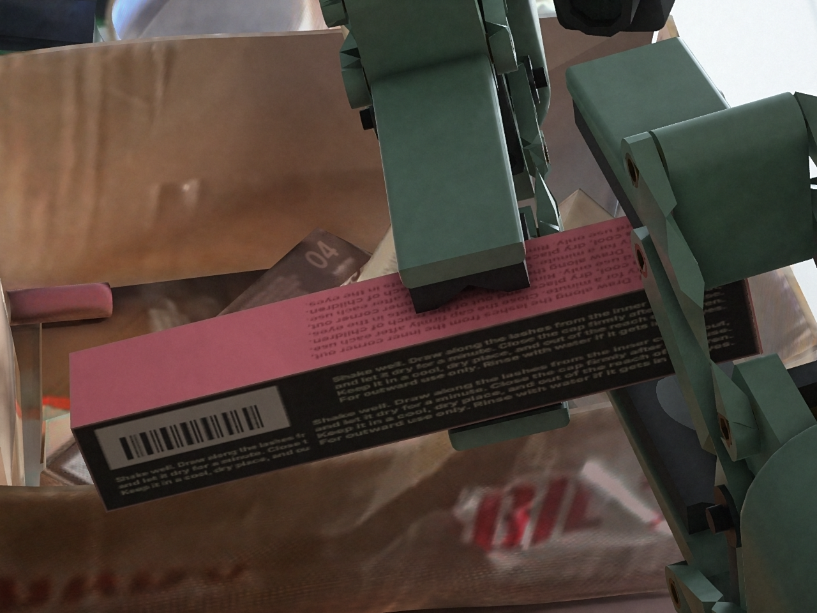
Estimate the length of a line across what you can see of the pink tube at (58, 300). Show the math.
Physical size: about 1.1 cm
Opposite edges: (57, 286), (60, 321)
Size in pixels = sqrt((60 - 57)^2 + (321 - 286)^2) = 35 px
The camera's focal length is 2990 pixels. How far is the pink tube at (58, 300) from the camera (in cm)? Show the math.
Depth = focal length * physical size / size in pixels = 2990 * 1.1 / 35 = 94.0 cm
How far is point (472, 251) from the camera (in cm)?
53.3
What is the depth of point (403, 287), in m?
0.548
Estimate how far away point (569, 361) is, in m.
0.542
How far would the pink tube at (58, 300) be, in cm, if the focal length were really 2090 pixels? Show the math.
Depth = focal length * physical size / size in pixels = 2090 * 1.1 / 35 = 65.7 cm
